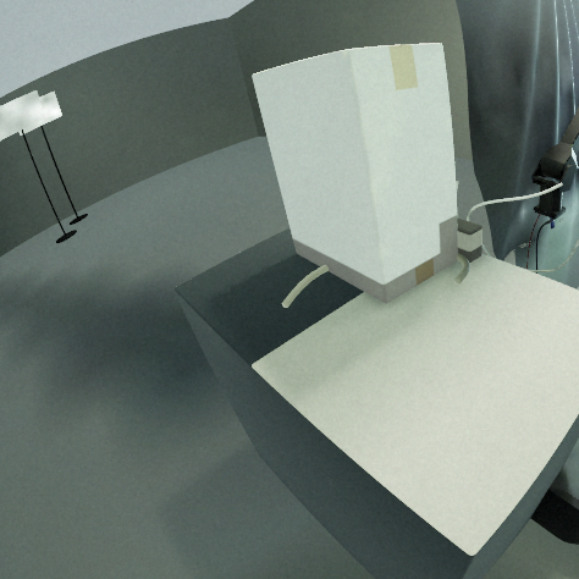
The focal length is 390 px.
Query: Give me the direct distance from the tall carton at (363, 186) to the point at (402, 120).
Result: 11.9 cm.
Query: Give me the direct distance from the small box at (474, 231) to the point at (563, 481).
Result: 65.2 cm.
Query: Give me the direct distance from the point at (572, 481) to the point at (373, 189).
Result: 83.3 cm.
Query: Give me the direct distance from the point at (275, 103) to the point at (313, 149).
Result: 13.1 cm.
Query: Tell me whether the point at (275, 103) is closer to the camera than the tall carton at (363, 186).
Result: No.
